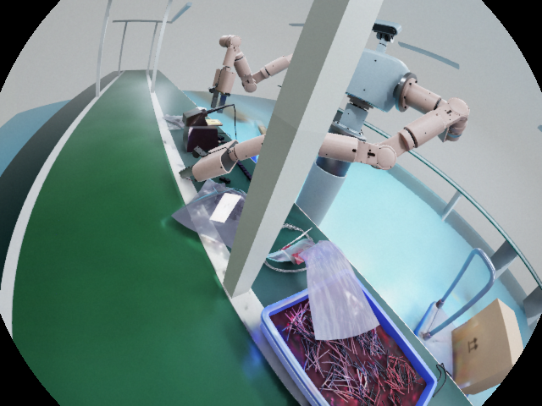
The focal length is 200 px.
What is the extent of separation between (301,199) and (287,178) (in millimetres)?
818

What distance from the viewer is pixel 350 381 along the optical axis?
0.23 m

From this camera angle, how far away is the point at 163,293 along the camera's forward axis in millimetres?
317

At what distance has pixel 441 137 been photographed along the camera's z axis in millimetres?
508

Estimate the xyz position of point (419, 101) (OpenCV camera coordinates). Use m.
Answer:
(0.509, -0.349, 0.496)

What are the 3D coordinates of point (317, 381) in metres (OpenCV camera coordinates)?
(0.073, 0.281, 0.224)

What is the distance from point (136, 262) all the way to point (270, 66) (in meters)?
1.01

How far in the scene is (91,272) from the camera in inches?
10.86

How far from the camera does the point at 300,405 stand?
0.21 m

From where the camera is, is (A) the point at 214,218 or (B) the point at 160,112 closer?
(A) the point at 214,218

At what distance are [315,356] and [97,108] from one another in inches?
67.77

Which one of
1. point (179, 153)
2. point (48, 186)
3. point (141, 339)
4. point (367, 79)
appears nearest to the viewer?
point (141, 339)

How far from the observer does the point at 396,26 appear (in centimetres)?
43.5

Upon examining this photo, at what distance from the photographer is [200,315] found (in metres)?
0.31

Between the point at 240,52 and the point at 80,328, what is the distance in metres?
1.08

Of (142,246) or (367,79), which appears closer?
(142,246)

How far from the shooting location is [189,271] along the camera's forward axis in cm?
37.3
